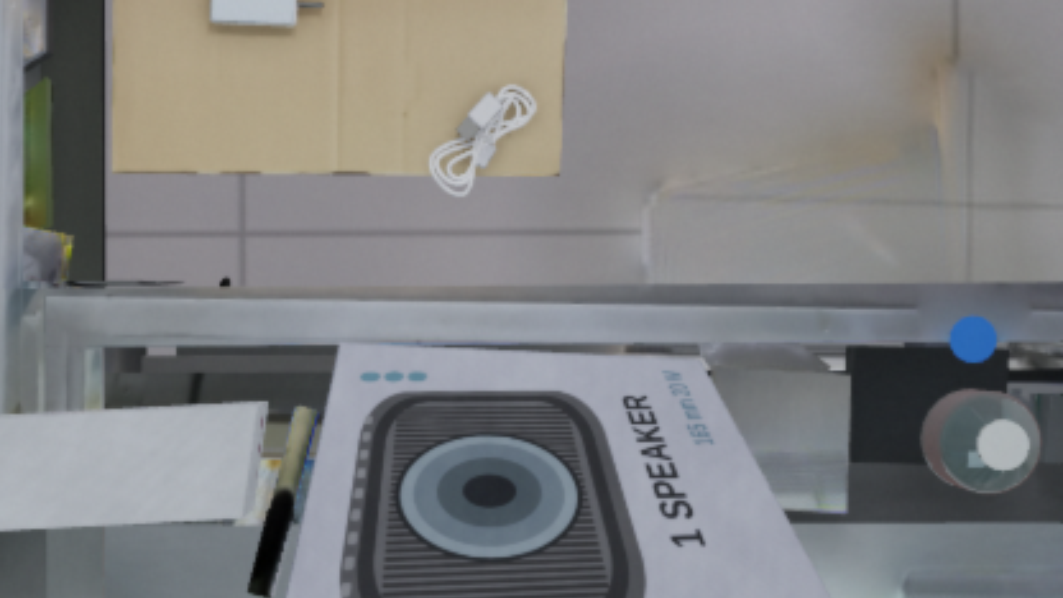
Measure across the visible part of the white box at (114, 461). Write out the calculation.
True size ≈ 7.0 cm
Opposite edges: (112, 409), (117, 523)
Size in pixels = sqrt((117 - 112)^2 + (523 - 409)^2) = 114 px
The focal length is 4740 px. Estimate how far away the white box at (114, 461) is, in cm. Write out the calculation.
Distance = focal length * true size / size in pixels = 4740 * 7.0 / 114 = 291.1 cm
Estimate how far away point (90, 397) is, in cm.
305.0
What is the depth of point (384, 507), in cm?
302.7
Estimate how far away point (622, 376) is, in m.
3.022
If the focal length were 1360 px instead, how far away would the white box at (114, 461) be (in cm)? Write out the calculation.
Distance = focal length * true size / size in pixels = 1360 * 7.0 / 114 = 83.5 cm
